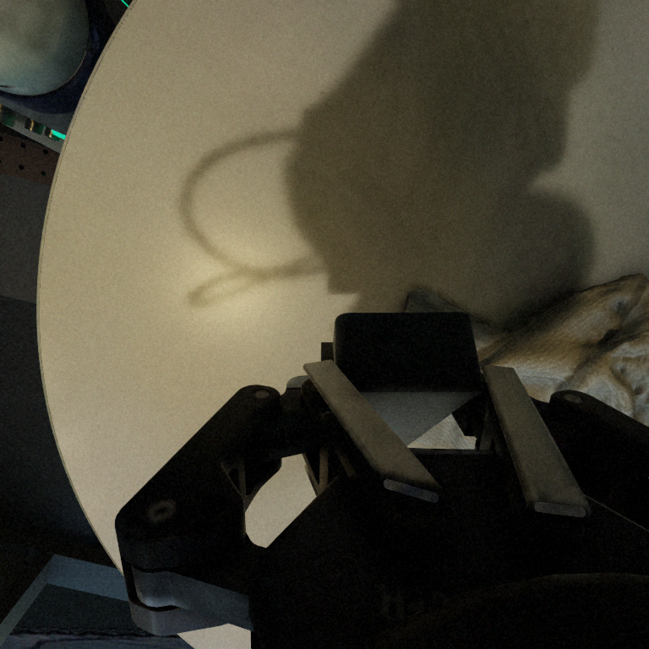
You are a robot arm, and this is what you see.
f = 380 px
please estimate depth for point 271,149
Round it.
Relative to the camera, point 271,149 sits at a depth of 12 in.

Depth estimate for point 127,553, please. Round it.
The range from the camera to point 127,553 is 3 in.

What's the range from the camera to point 275,153? Round it.
From where the picture was taken, point 275,153 is about 12 in away.

Okay, point 357,563 versus point 273,271: which one's closer to the camera?
In the depth comparison of point 357,563 and point 273,271, the closer one is point 357,563.

Tell me the distance between the camera and point 169,237. Round it.
Relative to the camera, point 169,237 sits at a depth of 12 in.

